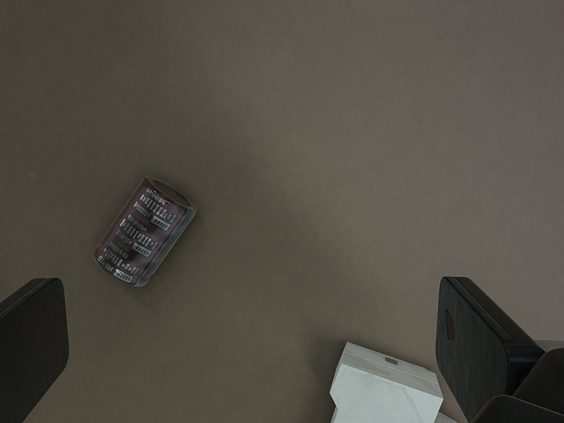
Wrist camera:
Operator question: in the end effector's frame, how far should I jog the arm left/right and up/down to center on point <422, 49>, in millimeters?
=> 73 mm to the right, then 73 mm up
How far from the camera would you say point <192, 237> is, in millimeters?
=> around 262 mm
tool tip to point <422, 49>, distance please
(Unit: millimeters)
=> around 164 mm
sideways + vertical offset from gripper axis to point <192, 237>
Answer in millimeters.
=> 39 mm to the left, then 19 mm down
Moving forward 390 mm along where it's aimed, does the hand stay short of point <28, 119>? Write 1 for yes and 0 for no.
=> 0
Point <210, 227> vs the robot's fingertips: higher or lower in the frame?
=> higher
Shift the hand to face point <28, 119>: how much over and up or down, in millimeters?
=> 131 mm to the left, then 39 mm up
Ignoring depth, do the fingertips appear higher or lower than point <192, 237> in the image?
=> lower
